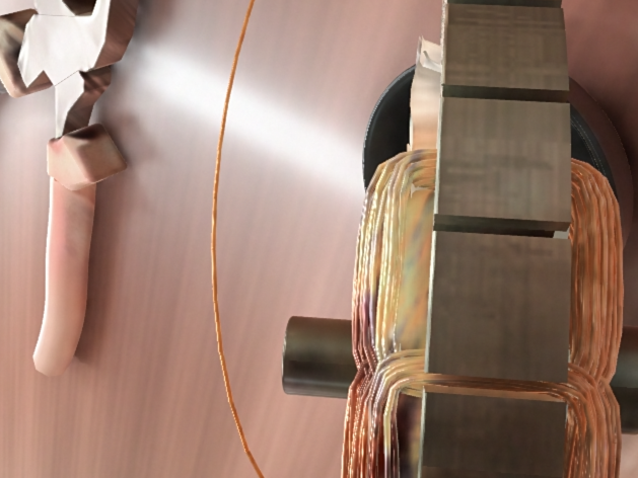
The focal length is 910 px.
<question>Is the pliers at <37, 60> set back farther from the camera than the slotted disc at <454, 311>? Return a boolean.</question>
<answer>true</answer>
<question>Let me know whether the point at <519, 124> is farther from the camera than 5 cm. Return a boolean.</question>
<answer>true</answer>
<question>Find the distance between the point at <524, 184> and the camera. I need it in centimeters. No need to be exact. Digits only.</question>
<answer>8</answer>
<question>Does the point at <613, 233> appear closer to the camera than the point at <56, 281> in this picture? Return a boolean.</question>
<answer>true</answer>
